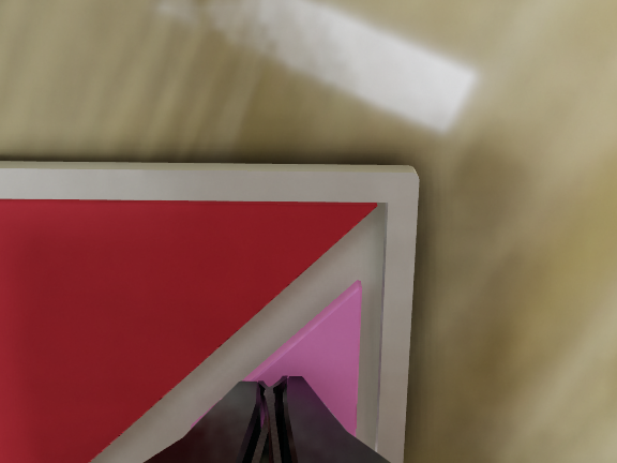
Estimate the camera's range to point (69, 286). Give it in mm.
123
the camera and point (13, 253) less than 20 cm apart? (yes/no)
Yes.
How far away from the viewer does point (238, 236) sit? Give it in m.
0.120
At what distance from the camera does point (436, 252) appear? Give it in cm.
12.9
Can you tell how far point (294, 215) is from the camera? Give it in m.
0.119
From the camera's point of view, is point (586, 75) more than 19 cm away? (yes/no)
No.
